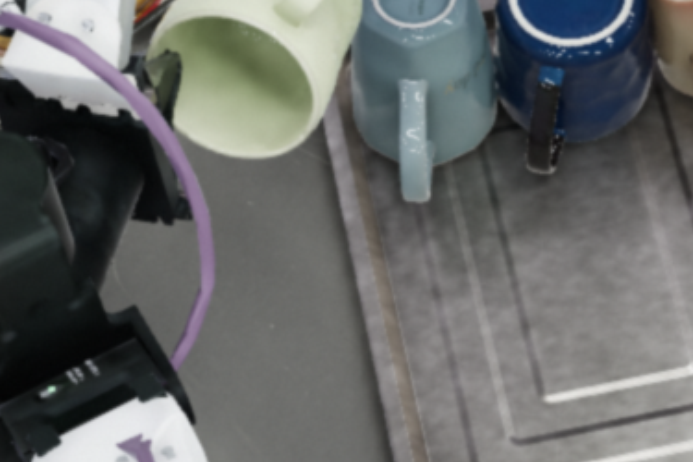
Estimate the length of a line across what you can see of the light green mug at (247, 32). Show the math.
Actual size: about 8.6 cm
Endpoints: (172, 4), (339, 68)
Size in pixels = sqrt((339 - 172)^2 + (68 - 4)^2) = 179 px
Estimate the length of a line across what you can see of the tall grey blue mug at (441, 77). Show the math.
Actual size: about 8.2 cm
Endpoints: (351, 77), (494, 77)
Size in pixels = 494 - 351 = 143 px
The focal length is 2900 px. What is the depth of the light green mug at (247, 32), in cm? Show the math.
Depth = focal length * actual size / size in pixels = 2900 * 8.6 / 179 = 139.3 cm
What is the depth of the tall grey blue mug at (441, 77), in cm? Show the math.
Depth = focal length * actual size / size in pixels = 2900 * 8.2 / 143 = 166.3 cm
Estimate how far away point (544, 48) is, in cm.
159.6
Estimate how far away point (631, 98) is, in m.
1.645
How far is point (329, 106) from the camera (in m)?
1.669
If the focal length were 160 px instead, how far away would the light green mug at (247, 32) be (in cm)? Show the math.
Depth = focal length * actual size / size in pixels = 160 * 8.6 / 179 = 7.7 cm
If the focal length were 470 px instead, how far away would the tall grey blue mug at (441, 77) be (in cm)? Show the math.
Depth = focal length * actual size / size in pixels = 470 * 8.2 / 143 = 27.0 cm
